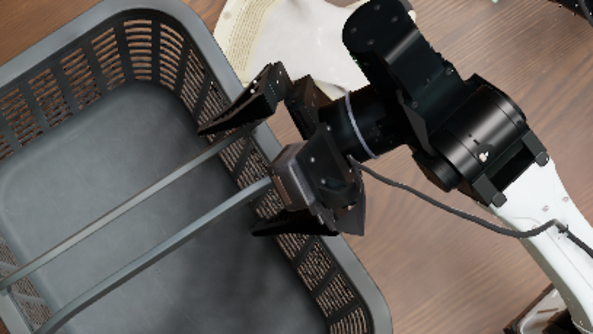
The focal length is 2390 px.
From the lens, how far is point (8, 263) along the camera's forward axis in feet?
7.625

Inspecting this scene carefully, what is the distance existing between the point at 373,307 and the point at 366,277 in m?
0.027

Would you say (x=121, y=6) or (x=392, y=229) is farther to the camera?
(x=392, y=229)

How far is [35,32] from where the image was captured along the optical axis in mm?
2473

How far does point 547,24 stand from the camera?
2494 mm

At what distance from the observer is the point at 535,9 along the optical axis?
2.496 meters

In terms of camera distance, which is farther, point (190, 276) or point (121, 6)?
point (190, 276)

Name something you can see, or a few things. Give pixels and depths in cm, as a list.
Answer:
- gray plastic basket [89, 199]: 242.4 cm

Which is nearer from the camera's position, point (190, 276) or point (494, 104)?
point (494, 104)

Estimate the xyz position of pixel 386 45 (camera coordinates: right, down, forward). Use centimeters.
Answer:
(7.1, -9.4, 186.2)

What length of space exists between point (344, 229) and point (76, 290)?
568 mm

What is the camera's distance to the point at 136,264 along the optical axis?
199.9cm

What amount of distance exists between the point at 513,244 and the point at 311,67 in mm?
280

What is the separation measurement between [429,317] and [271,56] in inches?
12.30

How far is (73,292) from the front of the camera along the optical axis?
2410 millimetres

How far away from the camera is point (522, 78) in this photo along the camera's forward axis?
2485 millimetres

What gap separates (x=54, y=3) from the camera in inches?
97.56

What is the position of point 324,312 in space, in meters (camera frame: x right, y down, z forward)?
(0.028, 0.146, 2.397)
